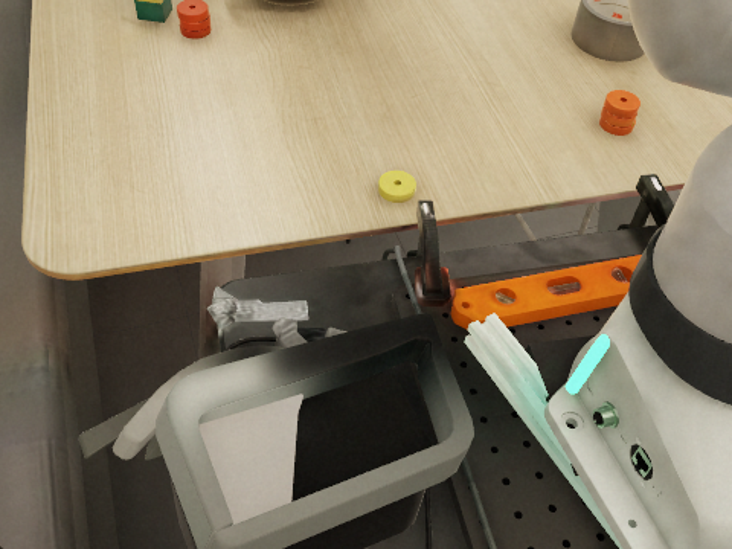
Q1. So how far away from us is the orange circle at (x=626, y=99) in this picture? Measure in inches.
A1. approx. 31.7 inches

Q2. how far away is the green block at (x=141, y=6) from the camera in this shot
Measure in inches.
A2. approx. 35.3 inches

Q3. Checking: how far is the point at (x=215, y=165) from my camera right now? Measure in inches.
A3. approx. 29.5 inches

Q4. Tell which is farther away: the point at (x=116, y=63) or the point at (x=105, y=220).
A4. the point at (x=116, y=63)

Q5. The yellow circle at (x=400, y=189) is how far from the camera? Measure in inches.
A5. approx. 28.6 inches

Q6. As seen in the photo, which lies farther from the camera: the point at (x=336, y=459) or the point at (x=394, y=209)?
A6. the point at (x=394, y=209)

